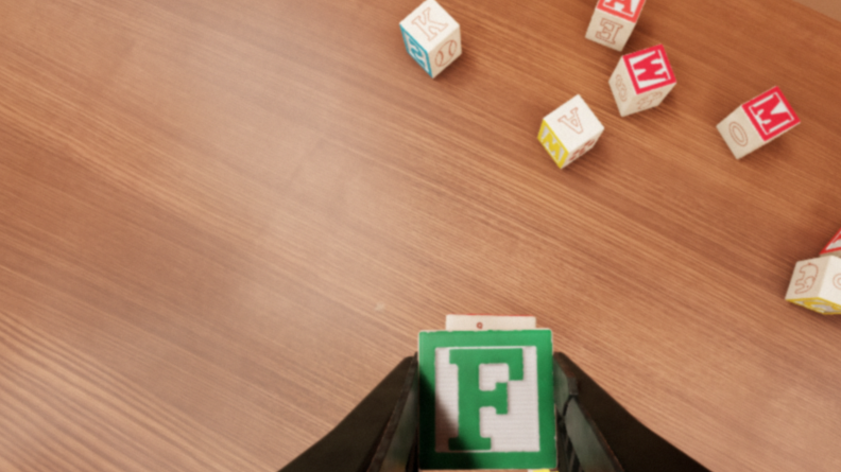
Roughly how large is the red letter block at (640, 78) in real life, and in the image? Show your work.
Actual size ≈ 4.1 cm
Edges: (632, 53), (650, 107)
Apparent size = √((650 − 632)² + (107 − 53)²) = 57 px
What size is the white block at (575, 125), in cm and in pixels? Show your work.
Actual size ≈ 4.0 cm
Edges: (545, 149), (593, 113)
Apparent size = √((593 − 545)² + (149 − 113)²) = 60 px
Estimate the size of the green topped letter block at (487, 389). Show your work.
Actual size ≈ 3.0 cm
Edges: (487, 329), (487, 469)
Apparent size = 469 − 329 = 140 px
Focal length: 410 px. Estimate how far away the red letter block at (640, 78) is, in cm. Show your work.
Distance from the camera = focal length × actual size ÷ apparent size = 410 × 4.1 ÷ 57 = 29.5 cm
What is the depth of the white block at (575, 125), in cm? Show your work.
Distance from the camera = focal length × actual size ÷ apparent size = 410 × 4.0 ÷ 60 = 27.3 cm
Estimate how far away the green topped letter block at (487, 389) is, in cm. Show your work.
Distance from the camera = focal length × actual size ÷ apparent size = 410 × 3.0 ÷ 140 = 8.8 cm
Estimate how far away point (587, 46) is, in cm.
31.1
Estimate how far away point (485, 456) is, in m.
0.086
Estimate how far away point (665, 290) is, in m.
0.294
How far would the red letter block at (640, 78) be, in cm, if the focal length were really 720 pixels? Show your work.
Distance from the camera = focal length × actual size ÷ apparent size = 720 × 4.1 ÷ 57 = 51.8 cm
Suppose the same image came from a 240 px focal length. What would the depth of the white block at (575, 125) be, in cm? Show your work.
Distance from the camera = focal length × actual size ÷ apparent size = 240 × 4.0 ÷ 60 = 16.0 cm
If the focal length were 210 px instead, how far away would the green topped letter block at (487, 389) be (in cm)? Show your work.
Distance from the camera = focal length × actual size ÷ apparent size = 210 × 3.0 ÷ 140 = 4.5 cm
